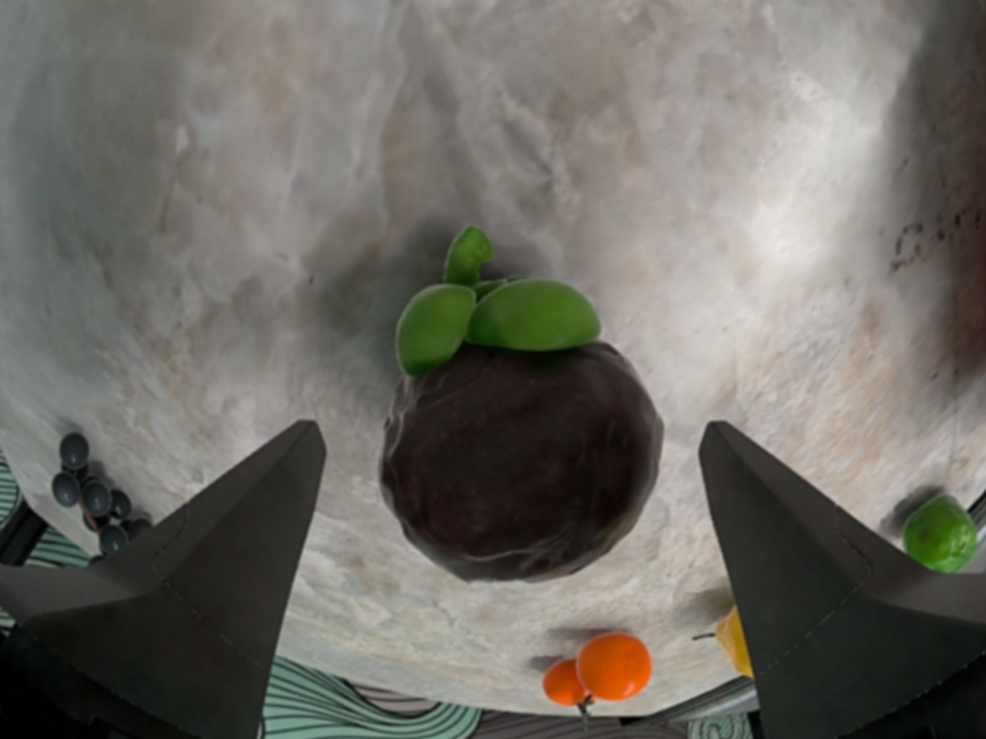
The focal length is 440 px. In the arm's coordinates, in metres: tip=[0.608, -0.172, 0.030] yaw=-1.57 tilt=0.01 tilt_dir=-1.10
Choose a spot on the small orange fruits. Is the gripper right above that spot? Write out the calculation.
Small orange fruits: at (613, 656)
Going straight down, the gripper lands at: (512, 362)
Error right in the image: about 0.053 m
Error up in the image: about -0.173 m
Image right, in the arm's axes = (cos(yaw), sin(yaw)) = (cos(-1.57), sin(-1.57)) = (0.001, -1.000)
Image up, in the arm's axes = (-sin(yaw), cos(yaw)) = (1.000, 0.001)
Move = error right * image right + error up * image up = 0.053 * (0.001, -1.000) + (-0.173) * (1.000, 0.001) = (-0.173, -0.053) m
Goal = tip + move = (0.608, -0.172) + (-0.173, -0.053) = (0.435, -0.225) m
Distance to move = sqrt((-0.173)^2 + (-0.053)^2) = 0.181 m
Lined up (within 0.02 m)? 0.181 >= 0.02, so no
